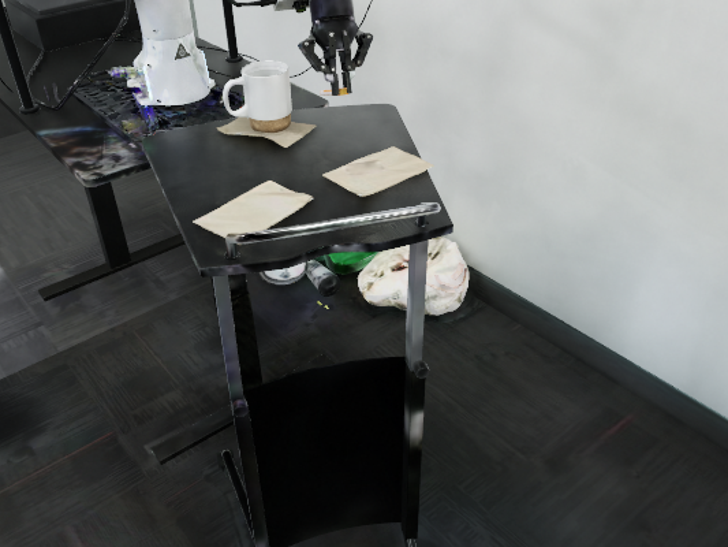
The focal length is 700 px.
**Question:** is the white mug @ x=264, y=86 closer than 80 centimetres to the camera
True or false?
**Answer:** false

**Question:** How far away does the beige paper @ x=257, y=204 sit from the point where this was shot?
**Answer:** 111 centimetres

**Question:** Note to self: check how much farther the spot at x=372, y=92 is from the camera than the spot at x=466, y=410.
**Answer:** 43 centimetres

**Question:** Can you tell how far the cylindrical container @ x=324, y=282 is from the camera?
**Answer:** 258 centimetres

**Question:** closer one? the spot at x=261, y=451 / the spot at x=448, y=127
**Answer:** the spot at x=261, y=451

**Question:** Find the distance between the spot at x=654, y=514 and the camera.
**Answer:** 178 centimetres

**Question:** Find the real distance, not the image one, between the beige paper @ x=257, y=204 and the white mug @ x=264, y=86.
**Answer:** 27 centimetres

